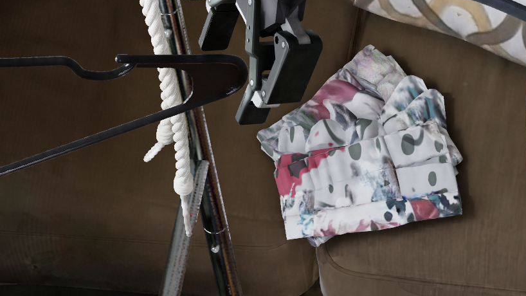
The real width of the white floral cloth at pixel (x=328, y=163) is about 0.21 m.
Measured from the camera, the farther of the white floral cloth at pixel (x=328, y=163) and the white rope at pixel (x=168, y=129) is the white floral cloth.
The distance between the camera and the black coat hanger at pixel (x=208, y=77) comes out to 1.85 m.
